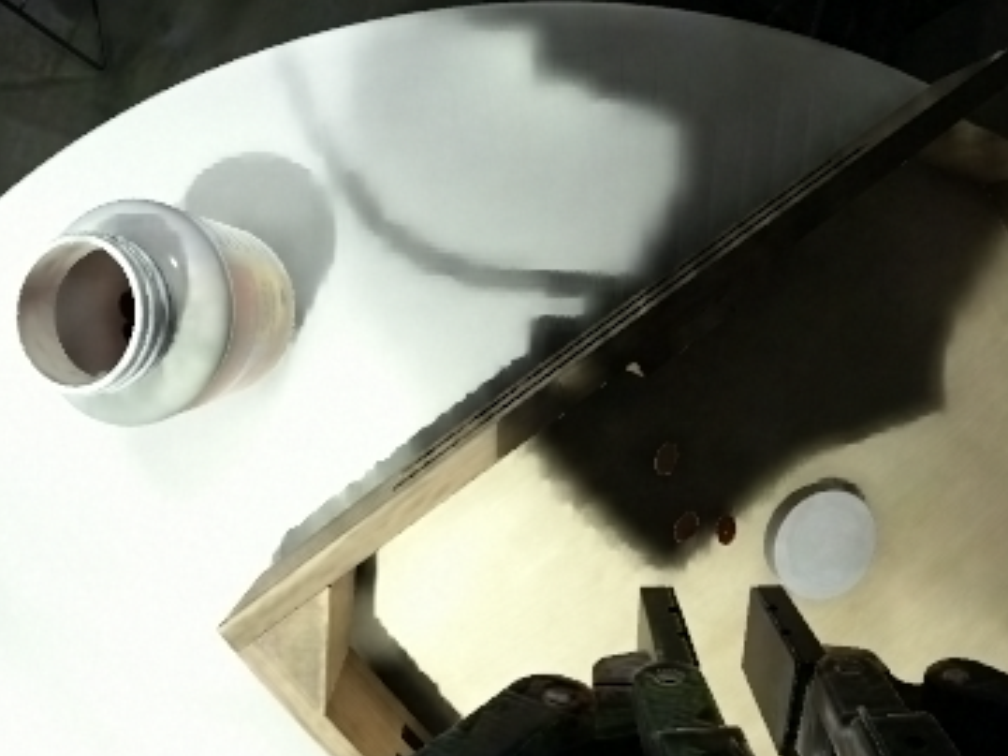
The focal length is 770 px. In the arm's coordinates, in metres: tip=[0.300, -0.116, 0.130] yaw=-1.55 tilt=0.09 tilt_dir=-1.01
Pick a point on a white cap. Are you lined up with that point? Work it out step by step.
White cap: pixel (840, 549)
Where the gripper would land: (633, 521)
Gap right in the image: about 0.072 m
Gap up in the image: about -0.009 m
Image right, in the arm's axes = (cos(yaw), sin(yaw)) = (cos(-1.55), sin(-1.55)) = (0.021, -1.000)
Image up, in the arm's axes = (-sin(yaw), cos(yaw)) = (1.000, 0.021)
Move = gap right * image right + gap up * image up = 0.072 * (0.021, -1.000) + (-0.009) * (1.000, 0.021) = (-0.007, -0.072) m
New position = tip + move = (0.300, -0.116) + (-0.007, -0.072) = (0.293, -0.188) m
Length of the move = sqrt((-0.007)^2 + (-0.072)^2) = 0.072 m
Lined up (within 0.02 m)? 0.072 >= 0.02, so no
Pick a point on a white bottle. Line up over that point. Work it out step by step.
White bottle: pixel (195, 290)
Where the gripper would land: (633, 521)
Gap right in the image: about -0.115 m
Gap up in the image: about 0.074 m
Image right, in the arm's axes = (cos(yaw), sin(yaw)) = (cos(-1.55), sin(-1.55)) = (0.021, -1.000)
Image up, in the arm's axes = (-sin(yaw), cos(yaw)) = (1.000, 0.021)
Move = gap right * image right + gap up * image up = -0.115 * (0.021, -1.000) + 0.074 * (1.000, 0.021) = (0.072, 0.117) m
New position = tip + move = (0.300, -0.116) + (0.072, 0.117) = (0.372, 0.001) m
Length of the move = sqrt(0.072^2 + 0.117^2) = 0.137 m
Lined up to begin with (within 0.02 m)? 0.137 >= 0.02, so no
